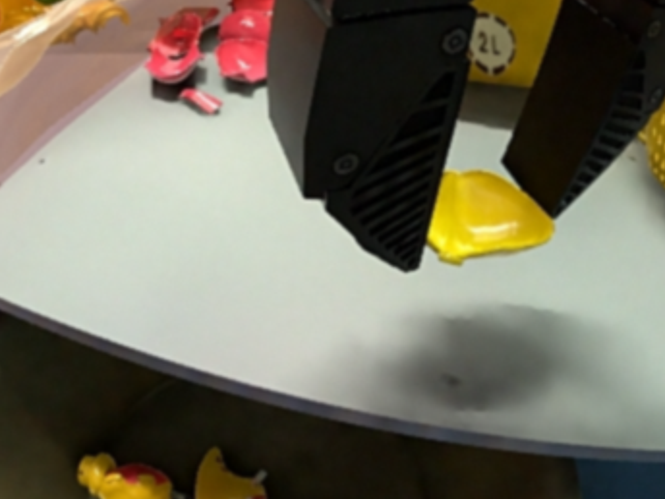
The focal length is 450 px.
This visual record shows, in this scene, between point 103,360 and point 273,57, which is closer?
point 273,57

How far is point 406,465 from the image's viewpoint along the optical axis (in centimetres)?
30.9

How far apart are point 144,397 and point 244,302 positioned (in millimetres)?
215

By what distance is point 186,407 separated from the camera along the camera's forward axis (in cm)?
32.6

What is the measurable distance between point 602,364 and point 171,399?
0.301 m

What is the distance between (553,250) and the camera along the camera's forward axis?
0.646ft

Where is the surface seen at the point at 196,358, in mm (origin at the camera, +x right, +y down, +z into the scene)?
(-50, 40, 156)

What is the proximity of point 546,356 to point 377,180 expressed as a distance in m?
0.123

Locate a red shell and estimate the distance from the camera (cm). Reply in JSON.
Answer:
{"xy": [250, 66], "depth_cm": 27.4}

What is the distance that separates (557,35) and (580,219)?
14.1 cm

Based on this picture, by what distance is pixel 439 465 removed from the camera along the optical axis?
0.279 metres

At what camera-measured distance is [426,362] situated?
160mm

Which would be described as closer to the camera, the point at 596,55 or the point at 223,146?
the point at 596,55

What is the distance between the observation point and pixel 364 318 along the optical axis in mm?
171

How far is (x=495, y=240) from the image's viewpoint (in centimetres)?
13.3

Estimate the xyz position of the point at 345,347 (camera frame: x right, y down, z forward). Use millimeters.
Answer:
(5, 36, 163)

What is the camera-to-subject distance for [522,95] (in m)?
0.281

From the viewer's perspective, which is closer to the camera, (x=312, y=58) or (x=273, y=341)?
(x=312, y=58)

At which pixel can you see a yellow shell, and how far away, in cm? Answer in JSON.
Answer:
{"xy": [505, 213], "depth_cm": 13.5}
